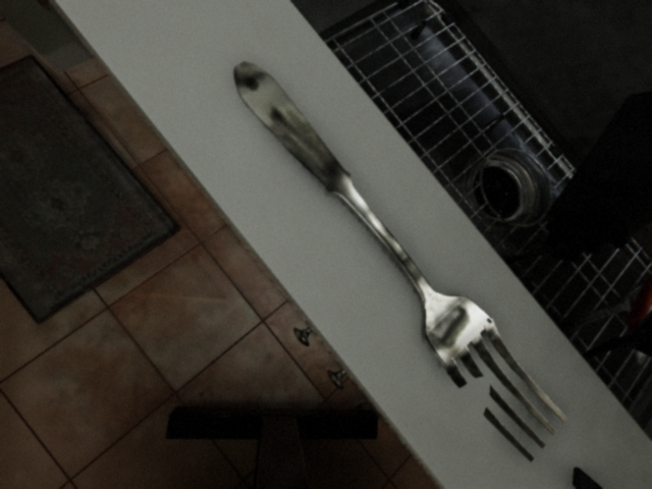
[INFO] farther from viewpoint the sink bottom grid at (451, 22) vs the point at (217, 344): the point at (217, 344)
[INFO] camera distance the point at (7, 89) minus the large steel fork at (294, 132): 0.82 m
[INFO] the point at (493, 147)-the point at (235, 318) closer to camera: the point at (493, 147)
